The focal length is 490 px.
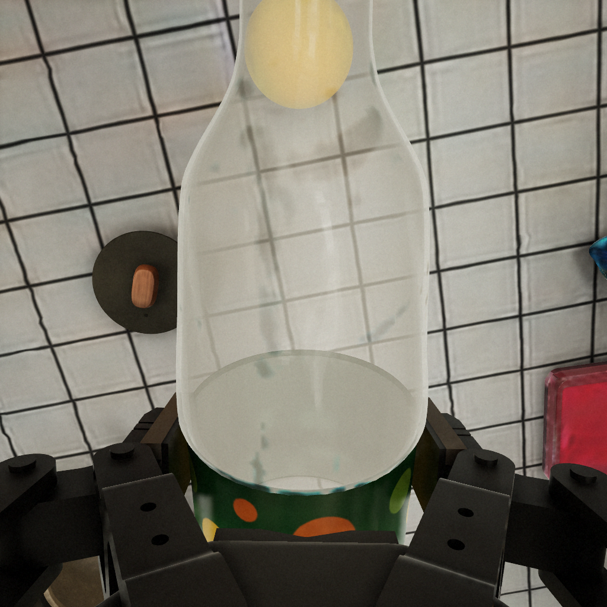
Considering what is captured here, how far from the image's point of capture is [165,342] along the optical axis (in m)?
0.299

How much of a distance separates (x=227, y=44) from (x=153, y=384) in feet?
0.655

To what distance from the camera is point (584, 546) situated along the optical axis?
98 millimetres

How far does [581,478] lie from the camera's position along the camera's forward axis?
9.9 cm

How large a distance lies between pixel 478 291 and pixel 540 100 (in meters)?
0.111

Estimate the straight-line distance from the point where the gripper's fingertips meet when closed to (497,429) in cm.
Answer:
22.8

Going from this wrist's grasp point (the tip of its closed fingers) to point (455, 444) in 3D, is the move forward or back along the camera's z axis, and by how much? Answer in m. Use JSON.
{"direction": "back", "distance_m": 0.035}

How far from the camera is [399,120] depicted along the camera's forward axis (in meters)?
0.266

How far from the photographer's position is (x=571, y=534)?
98 mm

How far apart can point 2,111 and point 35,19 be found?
0.048 m

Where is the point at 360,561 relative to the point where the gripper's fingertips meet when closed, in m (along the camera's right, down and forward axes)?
(0.009, 0.002, -0.075)

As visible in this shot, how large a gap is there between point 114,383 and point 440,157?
0.779ft

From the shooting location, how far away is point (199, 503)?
12.3 cm

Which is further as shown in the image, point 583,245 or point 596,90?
point 583,245

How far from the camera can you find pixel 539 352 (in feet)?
1.030

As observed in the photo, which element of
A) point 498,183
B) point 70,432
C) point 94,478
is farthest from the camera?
point 70,432

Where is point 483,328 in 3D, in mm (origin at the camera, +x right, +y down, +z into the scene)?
(113, 16, 307)

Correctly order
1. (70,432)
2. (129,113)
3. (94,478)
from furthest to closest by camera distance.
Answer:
(70,432), (129,113), (94,478)

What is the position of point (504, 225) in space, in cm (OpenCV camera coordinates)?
(11.8, -4.6, 28.7)

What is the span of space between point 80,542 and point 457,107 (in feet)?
0.857

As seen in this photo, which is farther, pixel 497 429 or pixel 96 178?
pixel 497 429

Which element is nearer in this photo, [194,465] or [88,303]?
[194,465]

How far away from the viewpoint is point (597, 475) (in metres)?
0.099

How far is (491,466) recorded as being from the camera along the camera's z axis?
0.343ft

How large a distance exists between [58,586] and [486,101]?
1.289ft

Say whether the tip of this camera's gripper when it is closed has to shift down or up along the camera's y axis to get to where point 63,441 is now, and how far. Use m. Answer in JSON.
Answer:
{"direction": "down", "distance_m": 0.052}

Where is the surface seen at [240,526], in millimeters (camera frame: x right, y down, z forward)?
(-14, 51, 112)
